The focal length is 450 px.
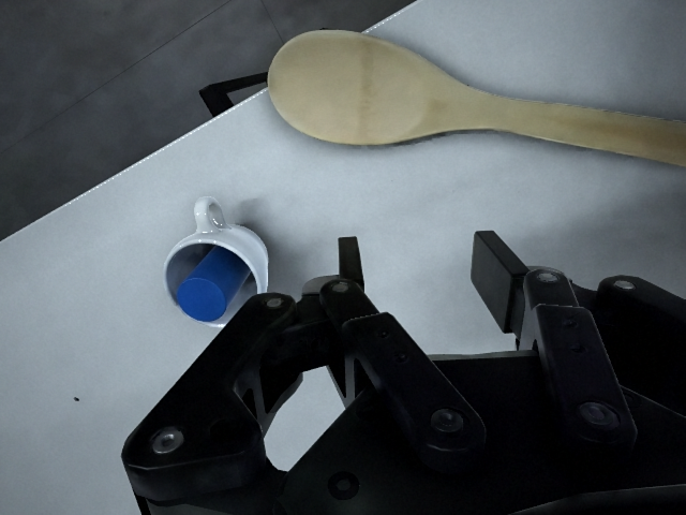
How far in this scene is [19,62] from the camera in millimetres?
1125

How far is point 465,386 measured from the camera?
3.61 inches

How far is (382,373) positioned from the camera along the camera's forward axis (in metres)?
0.086

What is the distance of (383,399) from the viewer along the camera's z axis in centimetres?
8.7

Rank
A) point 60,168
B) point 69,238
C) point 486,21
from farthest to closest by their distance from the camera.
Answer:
point 60,168
point 69,238
point 486,21

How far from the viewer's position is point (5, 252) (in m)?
0.337

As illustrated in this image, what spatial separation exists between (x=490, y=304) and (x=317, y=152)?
161 millimetres

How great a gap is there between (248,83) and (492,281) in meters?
0.376

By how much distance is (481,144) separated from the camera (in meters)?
0.262

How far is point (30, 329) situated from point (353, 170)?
302mm

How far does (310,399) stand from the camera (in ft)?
1.200

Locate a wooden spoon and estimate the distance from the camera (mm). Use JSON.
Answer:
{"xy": [345, 97], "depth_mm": 253}

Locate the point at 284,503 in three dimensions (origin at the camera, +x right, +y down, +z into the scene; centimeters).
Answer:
(-0.9, 3.9, 7.0)

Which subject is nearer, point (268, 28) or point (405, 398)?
point (405, 398)

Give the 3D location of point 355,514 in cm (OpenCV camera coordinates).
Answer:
(0.2, 3.9, 6.7)

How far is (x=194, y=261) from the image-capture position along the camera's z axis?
0.296m

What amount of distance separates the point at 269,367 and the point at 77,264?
0.277 metres

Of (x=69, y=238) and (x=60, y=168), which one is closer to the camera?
(x=69, y=238)
